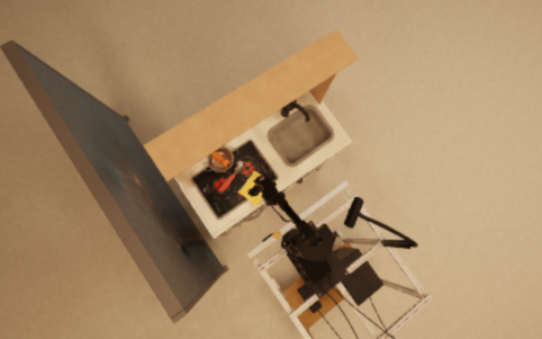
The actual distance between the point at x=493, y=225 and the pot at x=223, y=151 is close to 6 feet.
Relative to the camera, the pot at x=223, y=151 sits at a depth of 5 feet.
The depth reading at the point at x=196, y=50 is 7 feet.
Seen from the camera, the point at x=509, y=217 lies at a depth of 7 feet.
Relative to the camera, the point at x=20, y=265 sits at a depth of 6 feet.
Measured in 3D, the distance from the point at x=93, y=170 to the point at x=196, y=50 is 4 feet.
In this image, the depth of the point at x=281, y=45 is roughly 7 feet.
